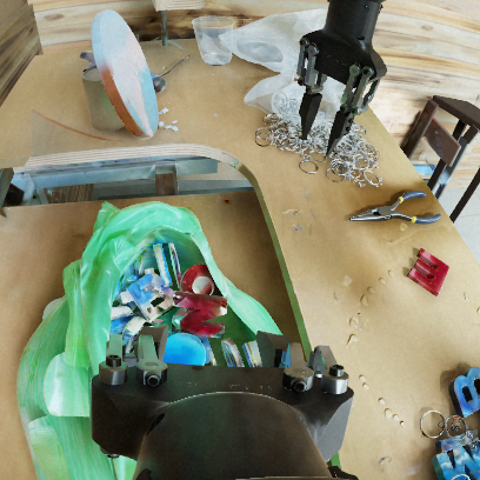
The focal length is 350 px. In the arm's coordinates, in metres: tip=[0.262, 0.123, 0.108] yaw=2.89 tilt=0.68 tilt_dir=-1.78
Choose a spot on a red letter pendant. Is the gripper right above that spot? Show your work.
Red letter pendant: at (215, 302)
Spot straight below the gripper: (208, 368)
Gap right in the picture: about 0.003 m
Gap up in the picture: about 0.052 m
Picture right, in the arm's axes = (cos(yaw), sin(yaw)) = (cos(2.89), sin(2.89)) = (-0.969, 0.249)
Picture up, in the arm's axes = (-sin(yaw), cos(yaw)) = (-0.249, -0.969)
Move = gap right * picture right + gap up * picture up = 0.003 * (-0.969, 0.249) + 0.052 * (-0.249, -0.969) = (-0.016, -0.050) m
New position = tip + move = (0.262, 0.123) + (-0.016, -0.050) = (0.246, 0.073) m
Length of the move = sqrt((-0.016)^2 + (-0.050)^2) = 0.052 m
Lined up (within 0.02 m)? 0.052 >= 0.02, so no
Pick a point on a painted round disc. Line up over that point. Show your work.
Painted round disc: at (133, 93)
Spot straight below the gripper: (208, 368)
Gap right in the picture: about -0.102 m
Gap up in the picture: about 0.272 m
Picture right, in the arm's axes = (cos(yaw), sin(yaw)) = (cos(2.89), sin(2.89)) = (-0.969, 0.249)
Picture up, in the arm's axes = (-sin(yaw), cos(yaw)) = (-0.249, -0.969)
Move = gap right * picture right + gap up * picture up = -0.102 * (-0.969, 0.249) + 0.272 * (-0.249, -0.969) = (0.031, -0.289) m
New position = tip + move = (0.262, 0.123) + (0.031, -0.289) = (0.293, -0.166) m
Length of the move = sqrt(0.031^2 + (-0.289)^2) = 0.291 m
Lined up already (within 0.02 m)? 0.291 >= 0.02, so no
